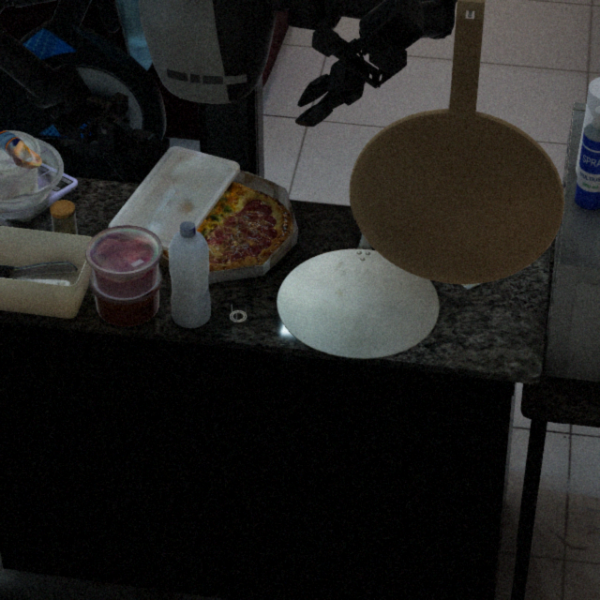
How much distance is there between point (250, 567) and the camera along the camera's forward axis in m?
4.160

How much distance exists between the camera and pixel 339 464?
3.879 meters

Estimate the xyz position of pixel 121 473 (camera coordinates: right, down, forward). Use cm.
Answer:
(-40.3, 39.3, 402.1)

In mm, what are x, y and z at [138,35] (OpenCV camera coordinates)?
(-480, -786, 5289)

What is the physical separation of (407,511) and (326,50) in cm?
107.0

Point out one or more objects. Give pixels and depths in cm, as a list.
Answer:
- silver round pizza peel (340,315): 374.7 cm
- round brown board (471,187): 332.9 cm
- translucent white plastic bottle (193,256): 359.1 cm

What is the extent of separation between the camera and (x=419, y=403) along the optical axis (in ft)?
12.196

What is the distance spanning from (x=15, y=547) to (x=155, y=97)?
1.564m

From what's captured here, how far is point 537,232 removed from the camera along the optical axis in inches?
132.68

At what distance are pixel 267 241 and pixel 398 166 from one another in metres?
0.649

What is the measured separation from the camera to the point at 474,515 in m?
3.912

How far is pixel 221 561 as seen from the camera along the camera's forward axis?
416.2 centimetres

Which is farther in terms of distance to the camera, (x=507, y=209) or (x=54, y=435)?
(x=54, y=435)

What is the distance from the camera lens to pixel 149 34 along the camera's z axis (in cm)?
397.4

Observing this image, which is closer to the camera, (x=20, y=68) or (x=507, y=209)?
(x=507, y=209)

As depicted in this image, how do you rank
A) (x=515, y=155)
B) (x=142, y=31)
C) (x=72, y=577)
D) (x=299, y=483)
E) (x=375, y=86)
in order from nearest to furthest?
1. (x=515, y=155)
2. (x=375, y=86)
3. (x=299, y=483)
4. (x=72, y=577)
5. (x=142, y=31)

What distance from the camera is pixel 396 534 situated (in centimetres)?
399.9

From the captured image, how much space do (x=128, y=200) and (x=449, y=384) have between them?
84.5 cm
